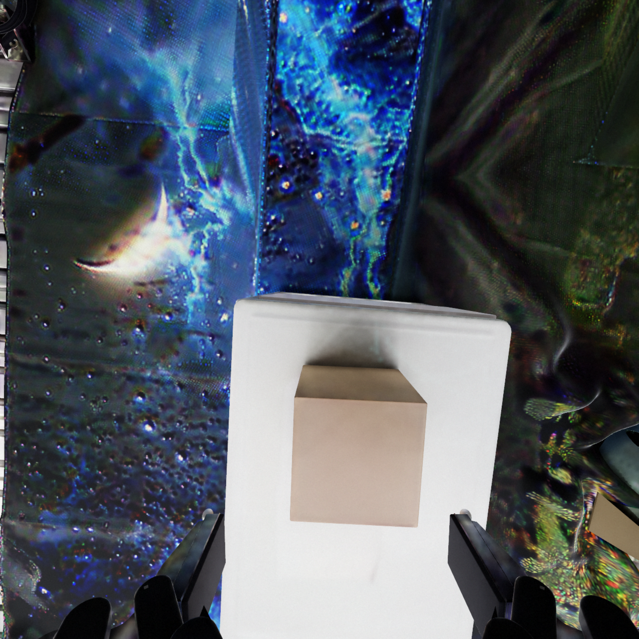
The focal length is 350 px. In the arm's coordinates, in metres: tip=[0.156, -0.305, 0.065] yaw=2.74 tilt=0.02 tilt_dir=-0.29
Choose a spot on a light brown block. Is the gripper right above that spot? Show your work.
Light brown block: pixel (383, 445)
Spot straight below the gripper: (334, 491)
Error right in the image ≈ 0.022 m
Error up in the image ≈ 0.022 m
Image right, in the arm's axes = (cos(yaw), sin(yaw)) = (cos(2.74), sin(2.74)) = (-0.920, 0.391)
Image up, in the arm's axes = (-sin(yaw), cos(yaw)) = (-0.391, -0.920)
Move = error right × image right + error up × image up = 0.022 × (-0.920, 0.391) + 0.022 × (-0.391, -0.920) = (-0.029, -0.012) m
New position = tip + move = (0.156, -0.305) + (-0.029, -0.012) = (0.127, -0.317) m
Length of the move = √((-0.029)² + (-0.012)²) = 0.031 m
Lined up (within 0.02 m)? 0.031 ≥ 0.02, so no
